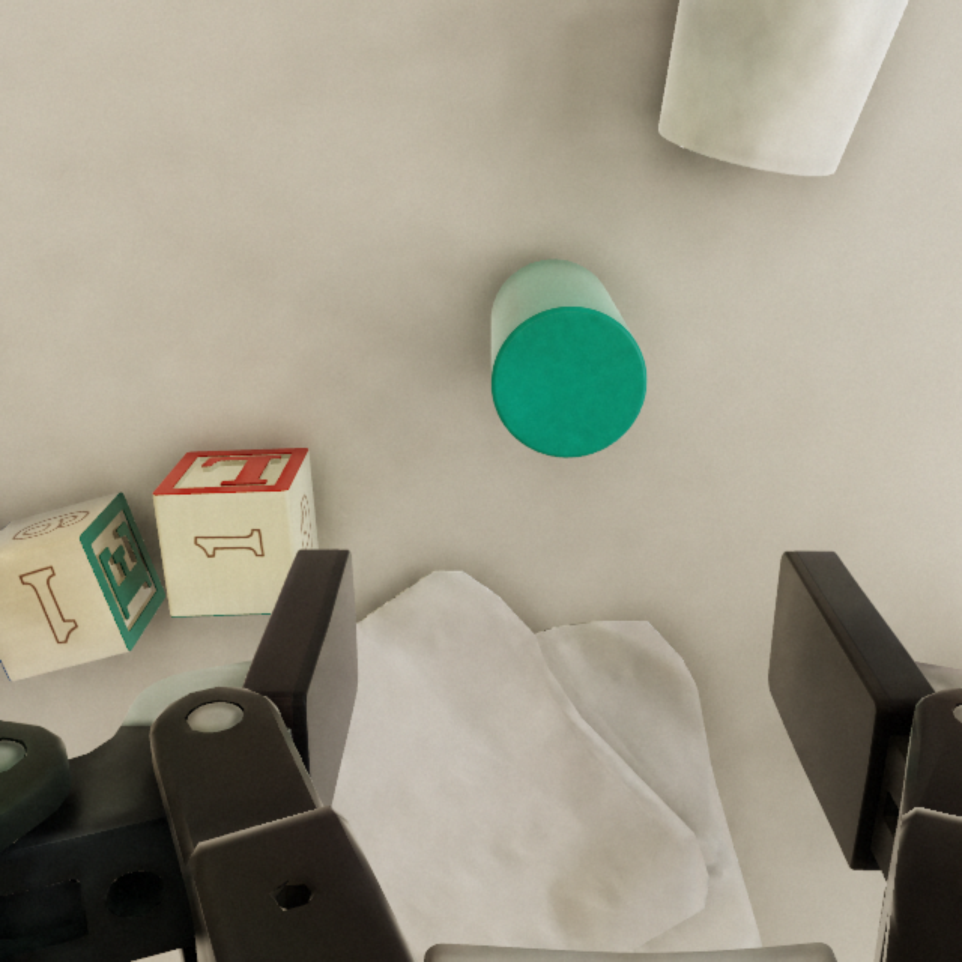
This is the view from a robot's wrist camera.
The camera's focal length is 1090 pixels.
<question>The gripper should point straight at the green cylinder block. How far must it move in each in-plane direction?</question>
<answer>0.8 centimeters right and 1.3 centimeters up</answer>
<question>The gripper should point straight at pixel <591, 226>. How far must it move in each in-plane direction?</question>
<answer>1.4 centimeters right and 3.6 centimeters up</answer>
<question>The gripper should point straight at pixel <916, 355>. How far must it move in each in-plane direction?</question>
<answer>9.1 centimeters right and 0.6 centimeters up</answer>
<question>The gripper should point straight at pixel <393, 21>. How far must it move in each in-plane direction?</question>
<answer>3.0 centimeters left and 7.8 centimeters up</answer>
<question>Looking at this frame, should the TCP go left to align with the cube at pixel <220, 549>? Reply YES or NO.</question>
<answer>YES</answer>
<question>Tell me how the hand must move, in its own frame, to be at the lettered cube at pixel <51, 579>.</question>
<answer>10.7 centimeters left, 3.7 centimeters down and 8.4 centimeters forward</answer>
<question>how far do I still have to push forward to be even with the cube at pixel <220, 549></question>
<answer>8.4 centimeters</answer>
